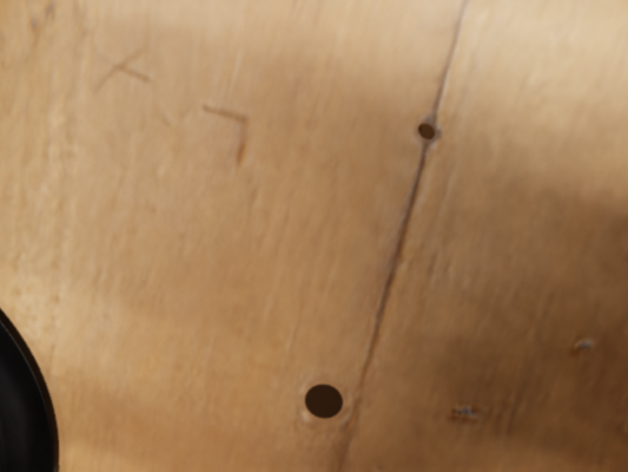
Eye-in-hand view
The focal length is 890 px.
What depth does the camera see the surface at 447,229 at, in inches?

7.5

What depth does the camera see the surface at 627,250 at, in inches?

7.3

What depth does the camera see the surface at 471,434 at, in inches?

8.1

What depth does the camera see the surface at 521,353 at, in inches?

7.7

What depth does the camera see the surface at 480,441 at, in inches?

8.1

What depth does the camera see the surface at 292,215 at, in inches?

7.8

